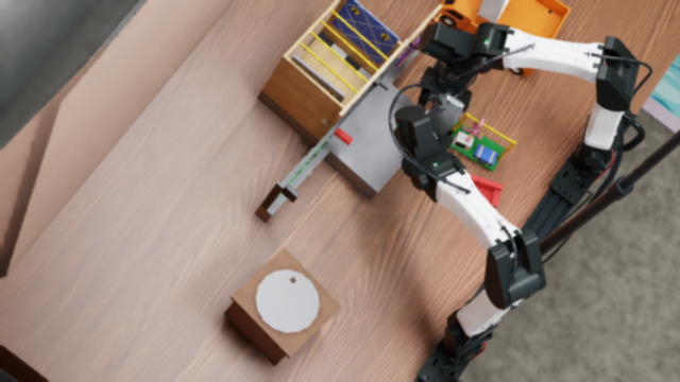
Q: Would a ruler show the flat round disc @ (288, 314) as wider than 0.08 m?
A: Yes
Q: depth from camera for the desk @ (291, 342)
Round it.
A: Around 3.7 m
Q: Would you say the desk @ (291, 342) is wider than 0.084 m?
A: Yes
